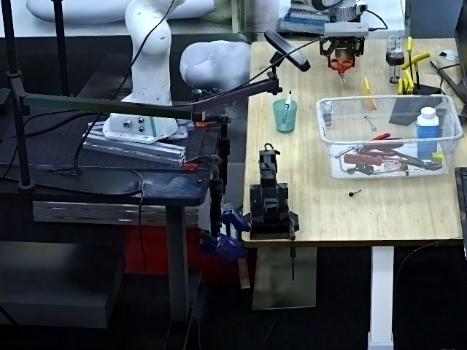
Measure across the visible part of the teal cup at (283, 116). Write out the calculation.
Physical size ≈ 6.5 cm
Opposite edges: (274, 116), (296, 116)
Size in the image = 296 - 274 = 22 px
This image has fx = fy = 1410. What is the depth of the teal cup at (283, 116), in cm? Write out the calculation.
Distance = focal length × physical size / size in the image = 1410 × 6.5 / 22 = 416.6 cm
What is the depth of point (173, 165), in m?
4.155
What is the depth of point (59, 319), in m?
4.564
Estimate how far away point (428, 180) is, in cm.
396.6
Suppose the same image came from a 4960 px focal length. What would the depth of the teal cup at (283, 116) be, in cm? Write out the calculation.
Distance = focal length × physical size / size in the image = 4960 × 6.5 / 22 = 1465.5 cm
